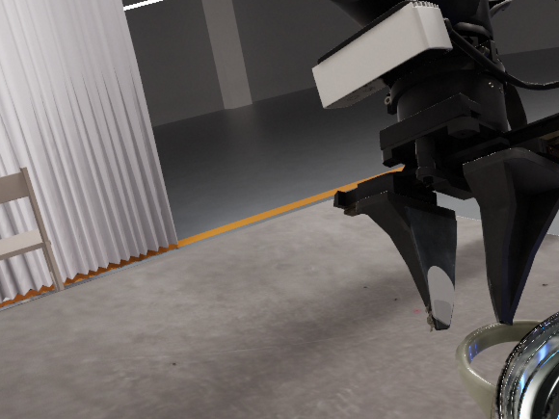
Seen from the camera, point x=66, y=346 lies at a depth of 64 centimetres.
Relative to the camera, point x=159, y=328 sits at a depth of 64 centimetres.
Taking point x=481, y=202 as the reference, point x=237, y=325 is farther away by 34 centimetres.
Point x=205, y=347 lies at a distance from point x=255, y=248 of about 31 centimetres.
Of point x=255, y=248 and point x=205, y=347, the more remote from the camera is point x=255, y=248.
